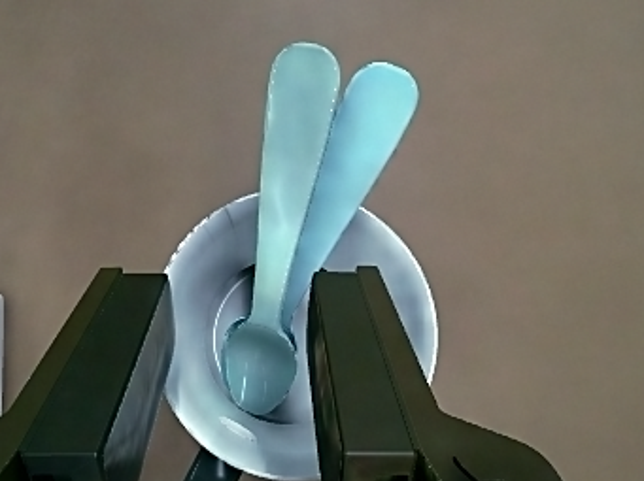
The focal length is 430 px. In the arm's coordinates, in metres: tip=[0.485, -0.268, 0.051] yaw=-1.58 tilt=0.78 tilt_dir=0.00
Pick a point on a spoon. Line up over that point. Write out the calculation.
Spoon: at (286, 144)
Spot straight below the gripper: (253, 331)
Error right in the image ≈ 0.013 m
Error up in the image ≈ 0.053 m
Image right, in the arm's axes = (cos(yaw), sin(yaw)) = (cos(-1.58), sin(-1.58)) = (-0.009, -1.000)
Image up, in the arm's axes = (-sin(yaw), cos(yaw)) = (1.000, -0.009)
Move = error right × image right + error up × image up = 0.013 × (-0.009, -1.000) + 0.053 × (1.000, -0.009) = (0.053, -0.013) m
Goal = tip + move = (0.485, -0.268) + (0.053, -0.013) = (0.538, -0.281) m
Distance to move = √(0.053² + (-0.013)²) = 0.055 m
Lined up before the move (within 0.02 m)? 0.055 ≥ 0.02, so no
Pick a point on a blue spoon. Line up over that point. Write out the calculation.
Blue spoon: at (354, 166)
Spot straight below the gripper: (253, 331)
Error right in the image ≈ 0.036 m
Error up in the image ≈ 0.047 m
Image right, in the arm's axes = (cos(yaw), sin(yaw)) = (cos(-1.58), sin(-1.58)) = (-0.009, -1.000)
Image up, in the arm's axes = (-sin(yaw), cos(yaw)) = (1.000, -0.009)
Move = error right × image right + error up × image up = 0.036 × (-0.009, -1.000) + 0.047 × (1.000, -0.009) = (0.047, -0.036) m
Goal = tip + move = (0.485, -0.268) + (0.047, -0.036) = (0.532, -0.304) m
Distance to move = √(0.047² + (-0.036)²) = 0.059 m
Lined up before the move (within 0.02 m)? 0.059 ≥ 0.02, so no
